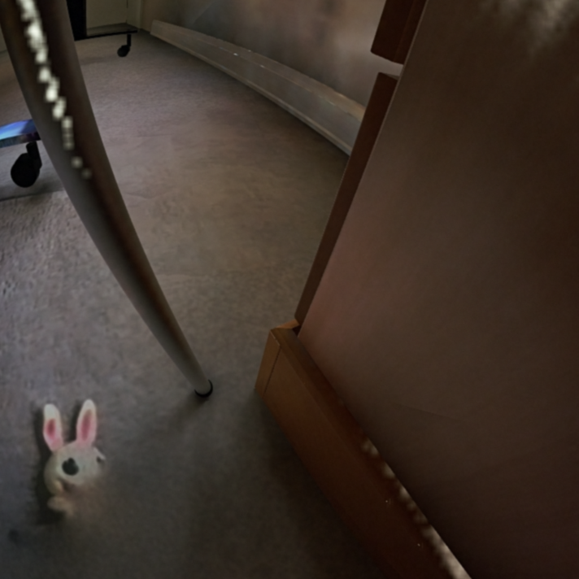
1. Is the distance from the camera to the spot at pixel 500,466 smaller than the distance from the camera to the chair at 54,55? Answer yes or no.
no
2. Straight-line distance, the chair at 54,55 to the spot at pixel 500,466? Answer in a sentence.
Measured in 3D, the distance from the chair at 54,55 to the spot at pixel 500,466 is 18.1cm.
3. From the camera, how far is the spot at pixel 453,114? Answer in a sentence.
The spot at pixel 453,114 lies at roughly 7.5cm from the camera.
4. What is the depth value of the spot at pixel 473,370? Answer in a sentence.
Along the camera's viewing axis, the spot at pixel 473,370 is 9.7cm out.
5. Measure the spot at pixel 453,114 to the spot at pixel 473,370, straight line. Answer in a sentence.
A string stretched from the spot at pixel 453,114 to the spot at pixel 473,370 would measure 8.4cm.
